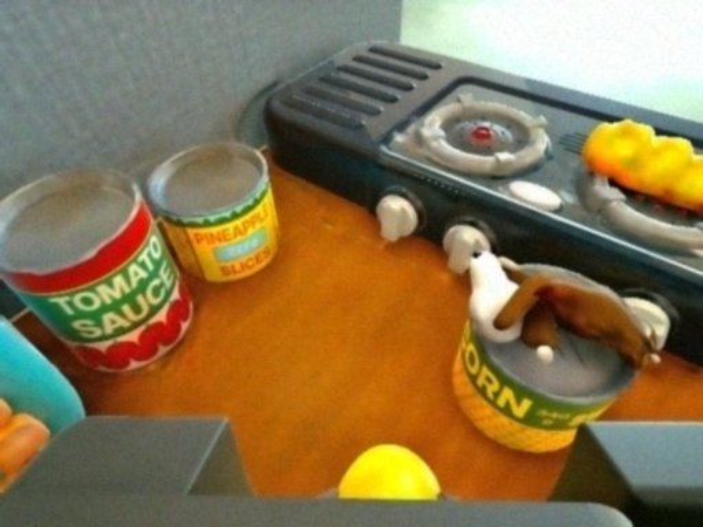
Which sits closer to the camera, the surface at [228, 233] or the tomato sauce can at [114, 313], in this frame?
tomato sauce can at [114, 313]
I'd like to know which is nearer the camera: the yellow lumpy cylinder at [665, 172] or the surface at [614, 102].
yellow lumpy cylinder at [665, 172]
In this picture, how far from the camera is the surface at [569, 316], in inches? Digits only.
6.0
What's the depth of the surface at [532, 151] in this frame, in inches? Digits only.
10.8
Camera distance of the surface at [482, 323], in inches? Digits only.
6.2
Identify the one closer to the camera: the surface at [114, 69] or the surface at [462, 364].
surface at [462, 364]
